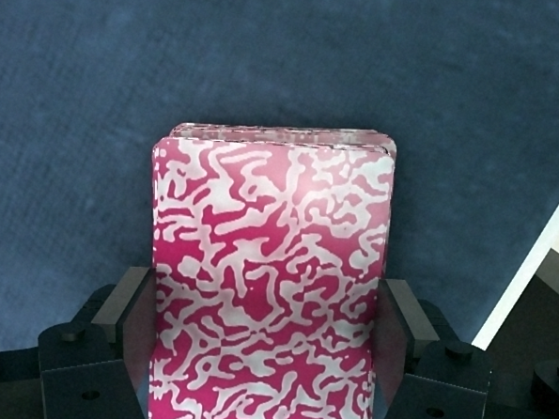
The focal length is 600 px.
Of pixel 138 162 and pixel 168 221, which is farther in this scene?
pixel 138 162

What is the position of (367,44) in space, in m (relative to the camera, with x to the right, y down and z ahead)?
(0.023, -0.044, 0.160)

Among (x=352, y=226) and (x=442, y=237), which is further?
(x=442, y=237)

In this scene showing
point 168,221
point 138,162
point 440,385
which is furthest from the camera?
point 138,162

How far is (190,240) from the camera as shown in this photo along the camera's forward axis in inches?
5.87

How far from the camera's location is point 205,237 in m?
0.149

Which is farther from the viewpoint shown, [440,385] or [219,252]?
[219,252]

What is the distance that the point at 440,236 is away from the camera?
173mm

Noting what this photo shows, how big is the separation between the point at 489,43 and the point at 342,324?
0.083 metres

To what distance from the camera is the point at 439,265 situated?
0.175 metres

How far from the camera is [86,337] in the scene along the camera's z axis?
0.109 meters

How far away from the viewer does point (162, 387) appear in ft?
0.523

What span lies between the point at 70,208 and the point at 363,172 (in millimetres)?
85

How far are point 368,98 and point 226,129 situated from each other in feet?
0.132

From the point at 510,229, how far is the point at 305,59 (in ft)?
0.248

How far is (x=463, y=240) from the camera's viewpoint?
17.3cm

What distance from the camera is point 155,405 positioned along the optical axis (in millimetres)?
161

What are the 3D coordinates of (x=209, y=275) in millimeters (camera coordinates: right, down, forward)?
(-18, 17, 151)

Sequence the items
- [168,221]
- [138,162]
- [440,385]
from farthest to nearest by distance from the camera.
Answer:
[138,162], [168,221], [440,385]

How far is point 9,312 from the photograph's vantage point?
0.179 meters

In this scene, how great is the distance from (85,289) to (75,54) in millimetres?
68

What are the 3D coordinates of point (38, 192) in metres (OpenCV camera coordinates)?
(-0.070, -0.005, 0.170)

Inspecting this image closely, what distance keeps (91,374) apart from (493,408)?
69mm
